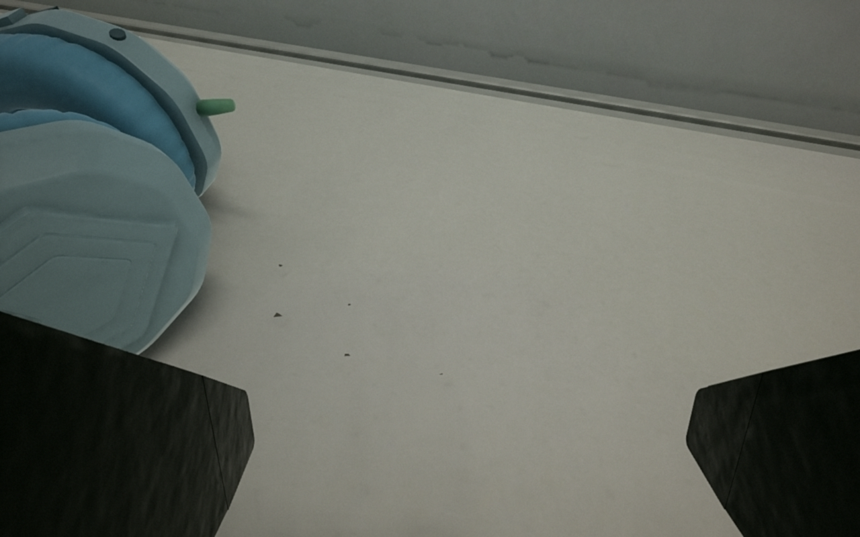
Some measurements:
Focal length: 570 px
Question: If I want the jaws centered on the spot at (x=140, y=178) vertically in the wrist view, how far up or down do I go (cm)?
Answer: 0.7 centimetres up.

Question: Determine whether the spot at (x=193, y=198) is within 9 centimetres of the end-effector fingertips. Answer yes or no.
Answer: No.

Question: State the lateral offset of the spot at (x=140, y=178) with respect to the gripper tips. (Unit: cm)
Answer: 9.7 centimetres left.

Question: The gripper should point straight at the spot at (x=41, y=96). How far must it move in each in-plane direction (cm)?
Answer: 14.9 centimetres left, then 2.7 centimetres up.

